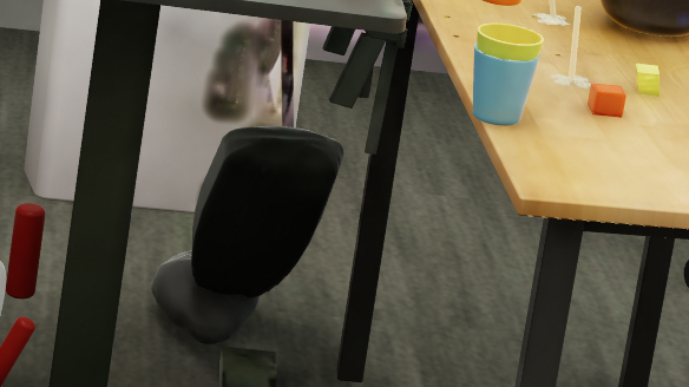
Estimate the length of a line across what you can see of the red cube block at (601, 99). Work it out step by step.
Physical size ≈ 4.5 cm
Edges: (588, 98), (625, 102)
Size in pixels = sqrt((625 - 588)^2 + (102 - 98)^2) = 37 px
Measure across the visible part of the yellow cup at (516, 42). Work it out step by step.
Physical size ≈ 7.5 cm
Edges: (476, 36), (541, 47)
Size in pixels = sqrt((541 - 476)^2 + (47 - 36)^2) = 66 px
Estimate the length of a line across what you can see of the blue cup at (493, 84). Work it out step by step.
Physical size ≈ 6.5 cm
Edges: (473, 81), (529, 91)
Size in pixels = sqrt((529 - 473)^2 + (91 - 81)^2) = 57 px
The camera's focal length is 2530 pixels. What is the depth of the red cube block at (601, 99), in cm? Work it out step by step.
Distance = focal length * physical size / size in pixels = 2530 * 4.5 / 37 = 307.7 cm
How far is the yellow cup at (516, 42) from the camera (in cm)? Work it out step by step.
Distance = focal length * physical size / size in pixels = 2530 * 7.5 / 66 = 287.5 cm
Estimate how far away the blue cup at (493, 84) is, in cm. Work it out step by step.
Distance = focal length * physical size / size in pixels = 2530 * 6.5 / 57 = 288.5 cm
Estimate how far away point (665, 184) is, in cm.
281.0
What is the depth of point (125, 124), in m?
3.395
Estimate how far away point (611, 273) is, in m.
4.554
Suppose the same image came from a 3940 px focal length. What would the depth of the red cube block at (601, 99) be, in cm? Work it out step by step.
Distance = focal length * physical size / size in pixels = 3940 * 4.5 / 37 = 479.2 cm
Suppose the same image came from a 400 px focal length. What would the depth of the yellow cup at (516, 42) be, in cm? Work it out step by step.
Distance = focal length * physical size / size in pixels = 400 * 7.5 / 66 = 45.5 cm
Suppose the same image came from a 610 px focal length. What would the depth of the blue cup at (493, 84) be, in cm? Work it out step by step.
Distance = focal length * physical size / size in pixels = 610 * 6.5 / 57 = 69.6 cm
